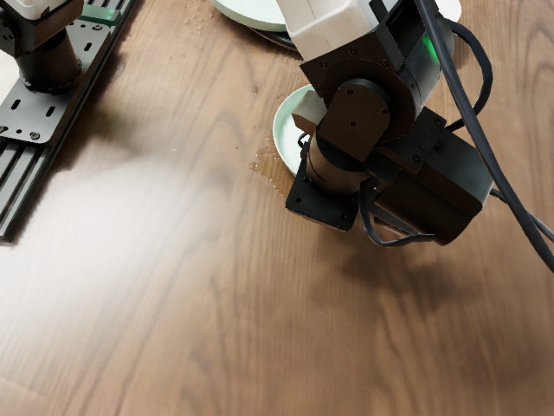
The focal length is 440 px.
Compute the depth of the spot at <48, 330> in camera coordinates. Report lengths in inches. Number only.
16.6
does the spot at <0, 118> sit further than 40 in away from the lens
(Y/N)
N.
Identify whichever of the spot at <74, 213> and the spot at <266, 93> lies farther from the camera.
spot at <266, 93>
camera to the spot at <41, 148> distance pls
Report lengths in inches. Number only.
19.2
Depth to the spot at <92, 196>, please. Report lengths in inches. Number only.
19.5
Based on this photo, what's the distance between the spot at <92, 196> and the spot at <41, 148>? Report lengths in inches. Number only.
2.9
